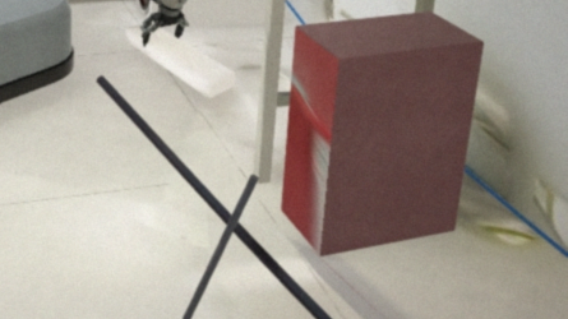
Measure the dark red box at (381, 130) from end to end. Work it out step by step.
Physical span ≈ 44.8 cm
Endpoints: (372, 246), (390, 15)
Span in the image = √((390 − 372)² + (246 − 15)²) = 232 px
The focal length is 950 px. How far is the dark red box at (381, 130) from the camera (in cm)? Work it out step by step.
Distance from the camera = focal length × physical span / span in the image = 950 × 44.8 / 232 = 183.4 cm
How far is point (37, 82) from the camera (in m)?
2.351
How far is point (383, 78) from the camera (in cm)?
171.0
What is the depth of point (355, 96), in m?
1.703
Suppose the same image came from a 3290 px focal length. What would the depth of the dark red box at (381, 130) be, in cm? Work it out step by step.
Distance from the camera = focal length × physical span / span in the image = 3290 × 44.8 / 232 = 635.3 cm
